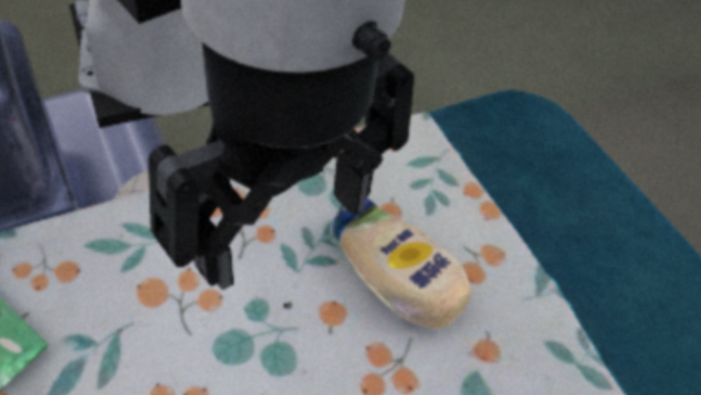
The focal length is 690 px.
I need to know if the cream mayonnaise bottle at (393,260) is closer than 100 cm to the camera. (yes/no)
=> yes
Need to know if point (46,331) is further from the camera than point (648,297). (yes/no)
=> no
In this picture, how far from the camera is point (141,156)? Reply in plain English.
=> Looking through the camera, point (141,156) is about 113.1 cm away.
Let me know the depth of point (625,191). Reply in plain English.
=> Seen from the camera, point (625,191) lies at a depth of 72.8 cm.
